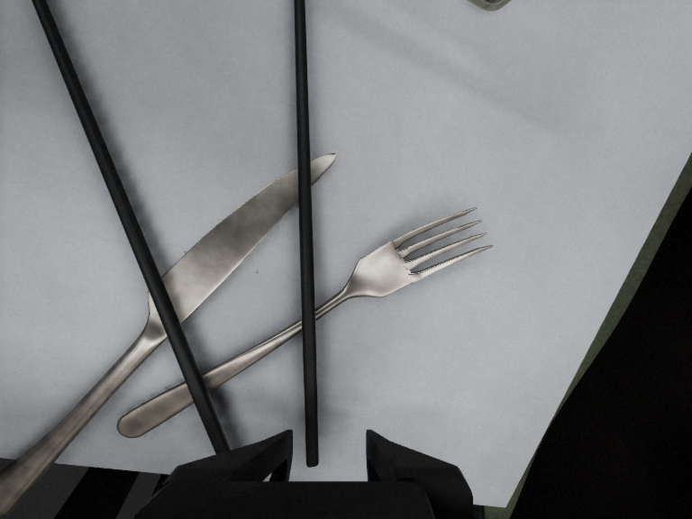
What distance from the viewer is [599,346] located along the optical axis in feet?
3.42

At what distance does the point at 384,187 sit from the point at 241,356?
10.5 centimetres

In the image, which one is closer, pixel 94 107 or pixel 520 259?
pixel 94 107

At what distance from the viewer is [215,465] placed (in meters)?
0.09

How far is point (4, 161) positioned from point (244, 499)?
5.82 inches

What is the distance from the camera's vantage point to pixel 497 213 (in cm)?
15.9

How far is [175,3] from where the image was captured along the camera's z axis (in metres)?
0.11

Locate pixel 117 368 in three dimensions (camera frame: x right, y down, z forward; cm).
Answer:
(-10.2, 4.9, 13.5)

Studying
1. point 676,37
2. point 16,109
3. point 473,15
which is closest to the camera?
point 16,109

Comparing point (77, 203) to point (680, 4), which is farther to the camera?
point (680, 4)

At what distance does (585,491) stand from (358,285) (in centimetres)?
130.3

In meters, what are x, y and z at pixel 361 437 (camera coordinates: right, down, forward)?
(0.009, 0.104, 0.177)

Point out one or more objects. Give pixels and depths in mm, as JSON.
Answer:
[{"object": "silver knife", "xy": [220, 250], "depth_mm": 135}, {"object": "black chopstick", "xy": [302, 32], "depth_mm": 117}, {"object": "silver fork", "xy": [368, 277], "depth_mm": 151}]

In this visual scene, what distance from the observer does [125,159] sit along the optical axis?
0.12 m

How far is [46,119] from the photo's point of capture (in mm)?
114

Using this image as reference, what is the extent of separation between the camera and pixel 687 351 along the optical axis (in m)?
0.86

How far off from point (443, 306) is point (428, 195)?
6.2 centimetres

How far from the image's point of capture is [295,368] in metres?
0.16
